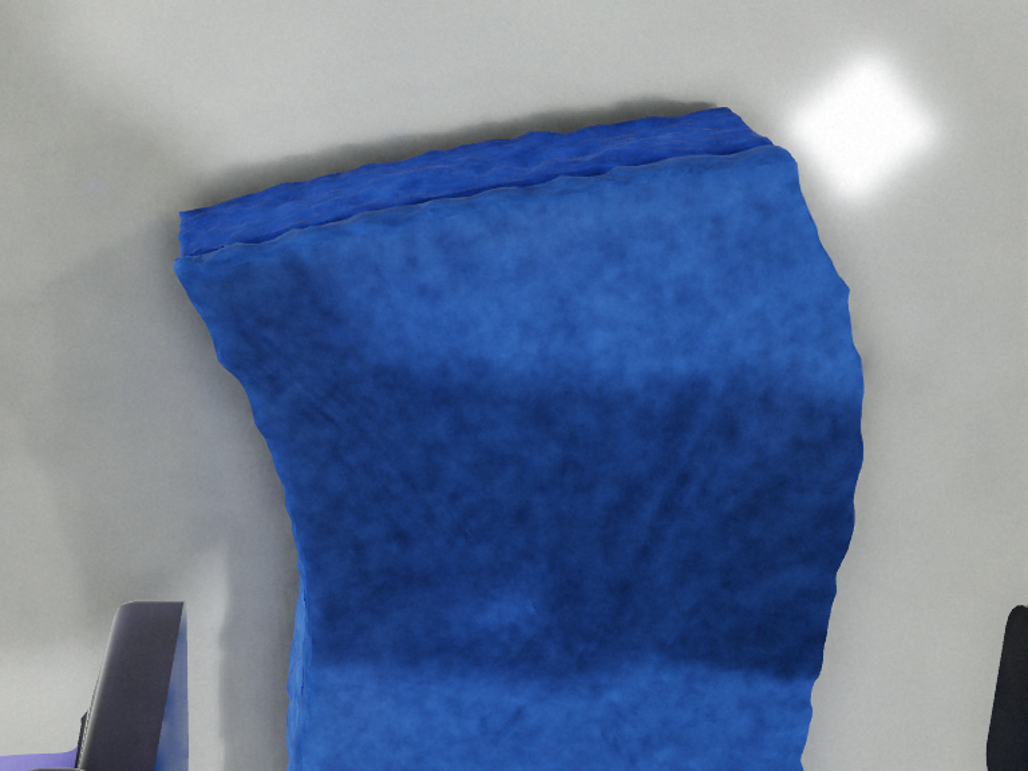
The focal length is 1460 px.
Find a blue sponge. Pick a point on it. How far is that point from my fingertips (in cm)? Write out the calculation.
Where the fingertips would meet: pixel (572, 627), depth ≈ 17.0 cm
Blue sponge: pixel (449, 384), depth ≈ 16.1 cm
Ahead = object depth - fingertip depth = 16.1 - 17.0 = -0.9 cm
Right of the fingertips ≈ -1.5 cm
Down from the fingertips ≈ -2.8 cm
Straight-line distance = √(ahead² + right² + down²) = √((-0.9)² + (-1.5)² + (-2.8)²) = 3.3 cm
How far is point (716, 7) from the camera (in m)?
0.174
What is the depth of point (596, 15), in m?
0.174
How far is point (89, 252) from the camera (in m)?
0.181
